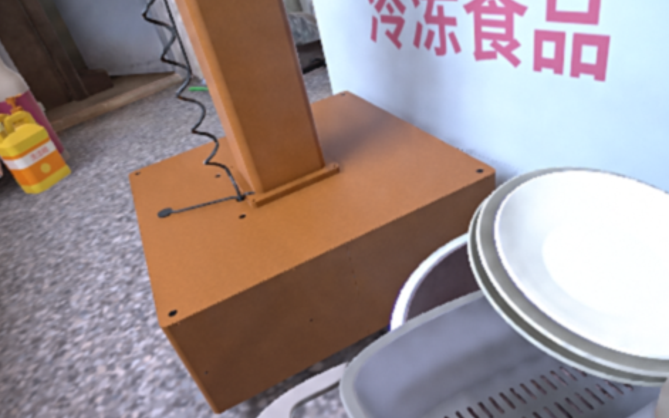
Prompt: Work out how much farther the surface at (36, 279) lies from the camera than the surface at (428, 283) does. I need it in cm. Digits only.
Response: 79

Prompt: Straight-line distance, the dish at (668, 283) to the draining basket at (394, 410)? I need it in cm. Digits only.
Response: 22

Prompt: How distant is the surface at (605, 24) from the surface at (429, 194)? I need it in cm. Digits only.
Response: 33

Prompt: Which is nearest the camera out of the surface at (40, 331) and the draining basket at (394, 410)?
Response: draining basket at (394, 410)

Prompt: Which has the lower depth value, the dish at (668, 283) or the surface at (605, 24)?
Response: dish at (668, 283)

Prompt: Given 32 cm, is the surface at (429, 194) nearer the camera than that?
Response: no

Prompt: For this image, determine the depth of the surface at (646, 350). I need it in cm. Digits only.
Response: 29

